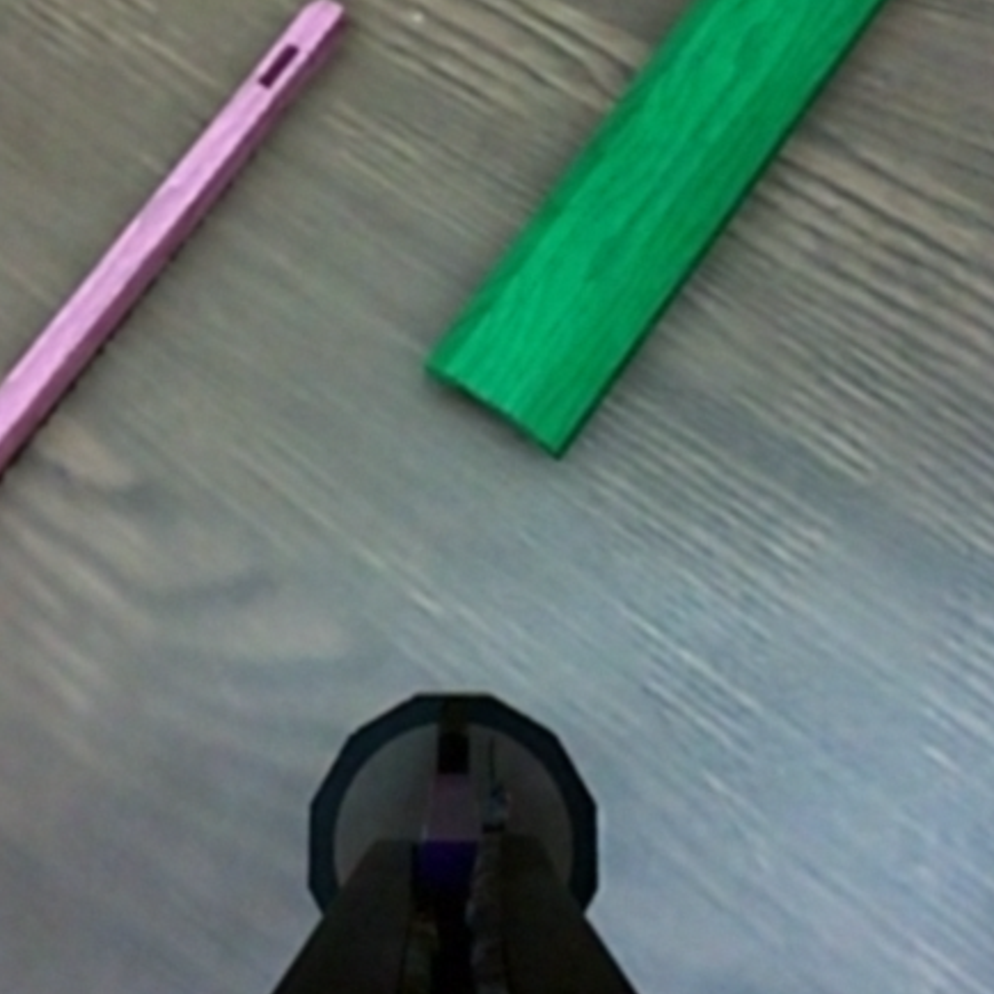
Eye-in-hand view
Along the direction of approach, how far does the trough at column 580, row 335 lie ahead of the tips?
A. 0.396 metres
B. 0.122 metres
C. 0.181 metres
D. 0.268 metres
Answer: C.
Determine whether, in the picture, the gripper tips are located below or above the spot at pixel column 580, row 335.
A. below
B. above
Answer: A.
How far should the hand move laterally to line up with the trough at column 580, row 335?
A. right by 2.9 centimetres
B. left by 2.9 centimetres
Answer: A.
